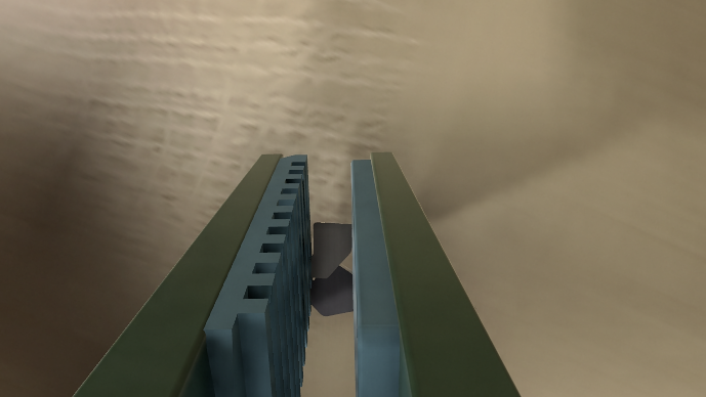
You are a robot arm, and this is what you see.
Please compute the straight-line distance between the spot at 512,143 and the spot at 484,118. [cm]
0.8 centimetres
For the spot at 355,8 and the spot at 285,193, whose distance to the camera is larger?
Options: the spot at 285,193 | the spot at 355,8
the spot at 355,8
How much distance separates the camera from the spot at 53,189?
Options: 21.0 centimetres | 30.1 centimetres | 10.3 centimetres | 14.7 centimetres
10.3 centimetres
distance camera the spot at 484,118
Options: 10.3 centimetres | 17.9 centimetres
10.3 centimetres
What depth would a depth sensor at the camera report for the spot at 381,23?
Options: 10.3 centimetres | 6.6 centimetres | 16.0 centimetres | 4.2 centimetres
10.3 centimetres
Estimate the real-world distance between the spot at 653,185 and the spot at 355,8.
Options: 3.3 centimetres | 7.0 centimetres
7.0 centimetres
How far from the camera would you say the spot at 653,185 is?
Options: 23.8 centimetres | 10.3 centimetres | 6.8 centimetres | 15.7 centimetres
10.3 centimetres
